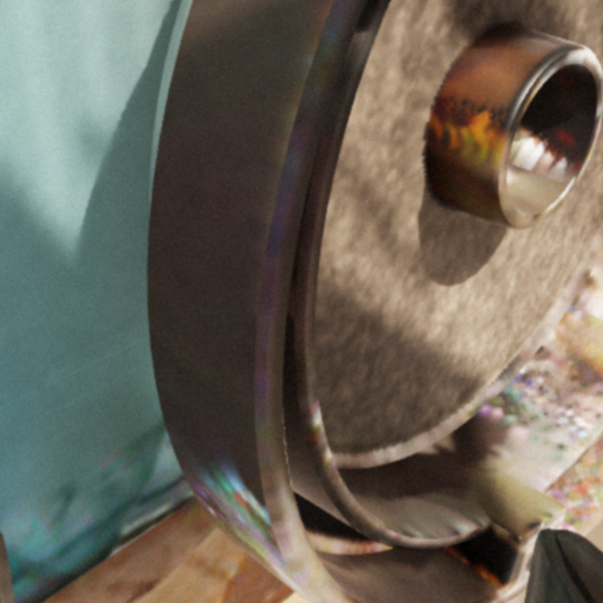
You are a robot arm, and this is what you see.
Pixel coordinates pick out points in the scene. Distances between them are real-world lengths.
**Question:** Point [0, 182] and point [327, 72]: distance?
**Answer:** 6.2 centimeters

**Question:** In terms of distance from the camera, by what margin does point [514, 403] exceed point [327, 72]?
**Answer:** 13.7 centimeters

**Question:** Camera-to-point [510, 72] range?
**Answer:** 19.0 centimeters

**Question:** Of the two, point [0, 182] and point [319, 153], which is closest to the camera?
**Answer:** point [319, 153]

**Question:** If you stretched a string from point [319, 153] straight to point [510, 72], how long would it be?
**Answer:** 6.8 centimeters

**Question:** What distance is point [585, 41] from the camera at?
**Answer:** 23.0 centimeters

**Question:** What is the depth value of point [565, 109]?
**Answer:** 21.4 centimeters

